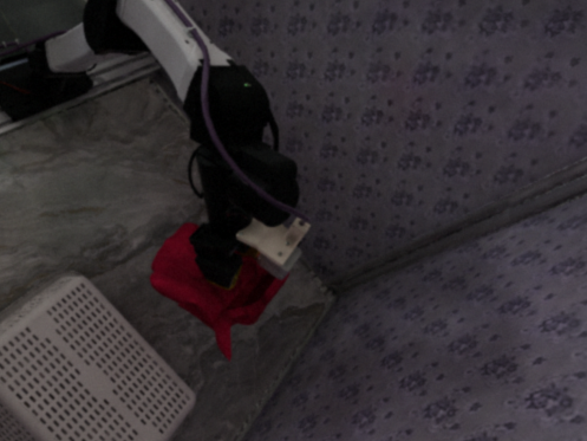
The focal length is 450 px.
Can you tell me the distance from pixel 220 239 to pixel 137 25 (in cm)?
28.2

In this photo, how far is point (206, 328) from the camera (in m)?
0.885

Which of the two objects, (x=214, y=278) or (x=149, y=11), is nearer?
(x=149, y=11)

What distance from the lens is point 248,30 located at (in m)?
0.935

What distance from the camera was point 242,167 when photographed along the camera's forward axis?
47.0 centimetres

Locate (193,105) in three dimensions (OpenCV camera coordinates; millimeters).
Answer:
(-108, -123, 470)

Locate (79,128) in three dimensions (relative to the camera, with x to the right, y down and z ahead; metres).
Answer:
(-0.447, -0.193, 0.891)

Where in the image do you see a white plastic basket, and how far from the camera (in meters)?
(18, 320), 0.606 meters

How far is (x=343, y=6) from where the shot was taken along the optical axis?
0.822m

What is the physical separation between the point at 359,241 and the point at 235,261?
1.899ft

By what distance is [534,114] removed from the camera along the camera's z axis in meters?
0.773

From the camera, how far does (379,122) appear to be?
0.905m

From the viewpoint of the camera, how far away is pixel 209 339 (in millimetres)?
879

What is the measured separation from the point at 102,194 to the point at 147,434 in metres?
0.461

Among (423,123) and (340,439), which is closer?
(340,439)

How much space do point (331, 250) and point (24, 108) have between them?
29.71 inches

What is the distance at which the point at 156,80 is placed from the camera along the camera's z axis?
113.7 cm

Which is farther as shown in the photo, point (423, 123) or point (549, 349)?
point (423, 123)
